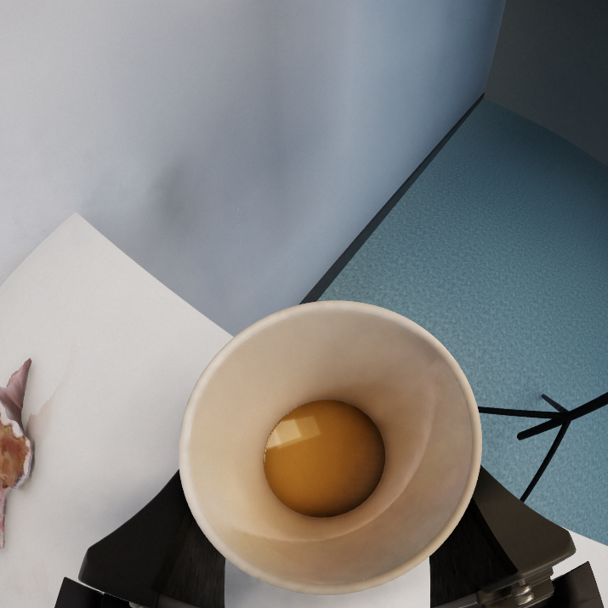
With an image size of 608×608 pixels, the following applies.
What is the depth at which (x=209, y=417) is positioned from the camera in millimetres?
75

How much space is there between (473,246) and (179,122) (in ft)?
4.30

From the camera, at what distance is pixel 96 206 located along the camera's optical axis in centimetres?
28.7

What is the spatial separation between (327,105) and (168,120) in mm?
383

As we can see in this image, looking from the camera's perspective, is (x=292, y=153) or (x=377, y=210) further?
(x=377, y=210)

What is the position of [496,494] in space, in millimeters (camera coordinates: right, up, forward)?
(50, -50, 58)

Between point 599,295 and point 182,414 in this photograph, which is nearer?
point 182,414

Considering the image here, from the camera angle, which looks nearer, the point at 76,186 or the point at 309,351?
the point at 309,351

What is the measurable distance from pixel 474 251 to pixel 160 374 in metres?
1.39

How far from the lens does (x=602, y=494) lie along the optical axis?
58.5 cm

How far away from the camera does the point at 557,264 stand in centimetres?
119.0

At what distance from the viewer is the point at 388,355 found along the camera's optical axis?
0.09 metres

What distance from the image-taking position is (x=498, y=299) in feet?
3.54

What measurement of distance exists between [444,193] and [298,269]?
3.600ft

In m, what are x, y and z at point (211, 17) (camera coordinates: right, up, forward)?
(-0.117, 0.354, 0.249)

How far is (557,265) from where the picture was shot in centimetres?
118.4

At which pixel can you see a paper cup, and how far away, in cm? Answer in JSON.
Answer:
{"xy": [297, 470], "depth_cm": 11.8}

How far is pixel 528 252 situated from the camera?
123.0 centimetres
